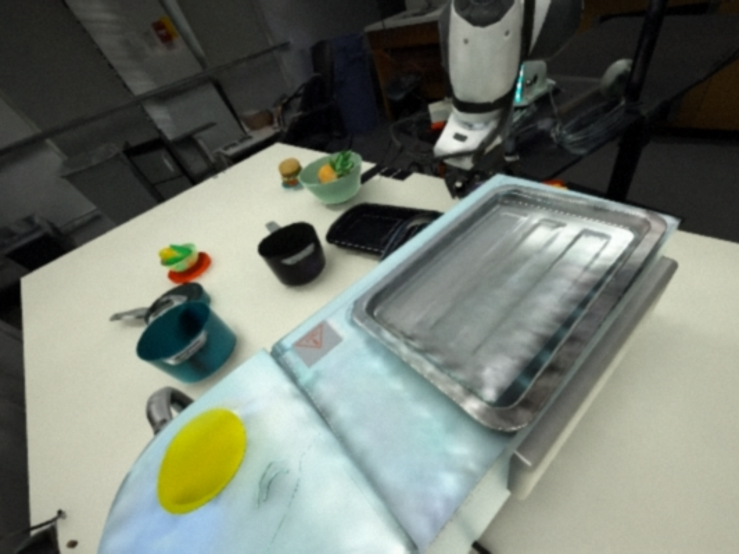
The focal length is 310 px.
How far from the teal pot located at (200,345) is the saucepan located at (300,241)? 0.286 m
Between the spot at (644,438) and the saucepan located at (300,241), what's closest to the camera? The spot at (644,438)
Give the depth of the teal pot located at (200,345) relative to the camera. 0.477 m
